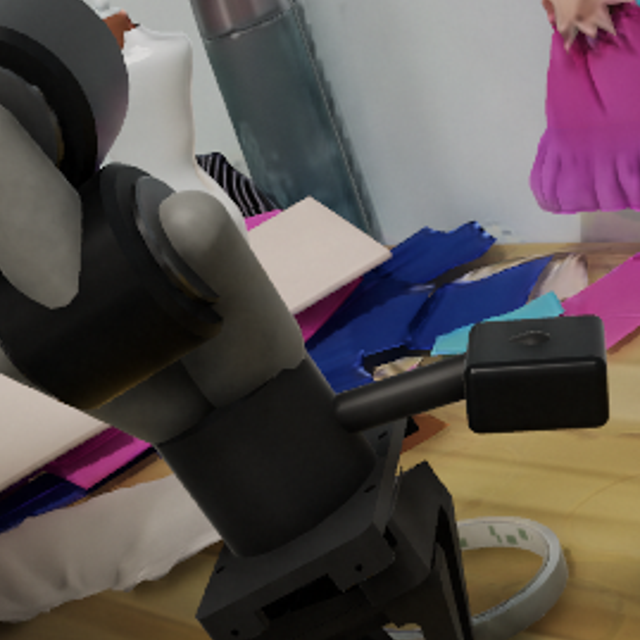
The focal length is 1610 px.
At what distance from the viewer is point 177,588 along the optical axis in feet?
2.421

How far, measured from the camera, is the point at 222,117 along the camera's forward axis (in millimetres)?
1241

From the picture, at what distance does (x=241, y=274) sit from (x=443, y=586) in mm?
116

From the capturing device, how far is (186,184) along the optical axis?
2.123 feet

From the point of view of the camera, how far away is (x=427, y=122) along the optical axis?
3.531ft

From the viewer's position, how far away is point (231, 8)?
1.074m

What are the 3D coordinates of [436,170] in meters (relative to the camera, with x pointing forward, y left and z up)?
(1.090, -0.078, 0.099)

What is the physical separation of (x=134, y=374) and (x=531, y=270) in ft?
1.761

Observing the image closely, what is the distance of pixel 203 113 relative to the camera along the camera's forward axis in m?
1.256

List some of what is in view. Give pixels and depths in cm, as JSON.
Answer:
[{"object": "white tape roll", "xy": [519, 612], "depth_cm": 60.0}, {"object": "grey flask", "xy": [274, 77], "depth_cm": 108.8}]

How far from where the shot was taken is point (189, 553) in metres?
0.744

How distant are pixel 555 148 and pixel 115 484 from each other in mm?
308

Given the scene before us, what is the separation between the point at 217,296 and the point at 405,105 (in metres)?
0.641

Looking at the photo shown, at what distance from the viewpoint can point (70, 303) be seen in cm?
44.5

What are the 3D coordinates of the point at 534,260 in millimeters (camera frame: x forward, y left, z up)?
(980, -129, 35)
